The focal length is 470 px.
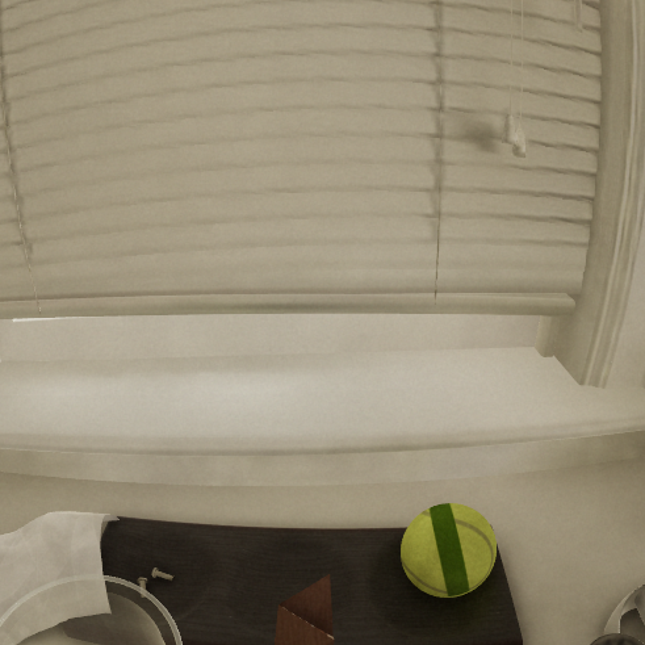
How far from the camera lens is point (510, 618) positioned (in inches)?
9.64

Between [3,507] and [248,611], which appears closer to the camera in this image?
[248,611]

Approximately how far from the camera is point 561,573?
0.286 m

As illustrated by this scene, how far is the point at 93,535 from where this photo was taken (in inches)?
10.69

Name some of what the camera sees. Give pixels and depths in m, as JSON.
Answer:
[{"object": "yellow tennis ball", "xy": [443, 562], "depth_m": 0.251}]

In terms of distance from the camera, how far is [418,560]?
0.856ft

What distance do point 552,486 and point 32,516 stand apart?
1.531ft

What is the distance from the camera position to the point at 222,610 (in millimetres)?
260

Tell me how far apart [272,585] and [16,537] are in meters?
0.189

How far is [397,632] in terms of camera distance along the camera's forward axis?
0.803 ft

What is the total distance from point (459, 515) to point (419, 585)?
5.2cm

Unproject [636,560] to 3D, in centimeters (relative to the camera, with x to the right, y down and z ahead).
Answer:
(25.1, 18.2, 28.3)

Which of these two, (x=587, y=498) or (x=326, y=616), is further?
(x=587, y=498)

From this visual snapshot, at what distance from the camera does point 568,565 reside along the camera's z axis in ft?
0.957

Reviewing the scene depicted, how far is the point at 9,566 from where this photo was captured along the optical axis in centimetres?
24.6

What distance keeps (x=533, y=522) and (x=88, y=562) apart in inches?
13.31

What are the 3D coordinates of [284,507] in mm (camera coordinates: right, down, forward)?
(-31, 152, 367)

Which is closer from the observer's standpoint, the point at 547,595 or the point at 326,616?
the point at 326,616
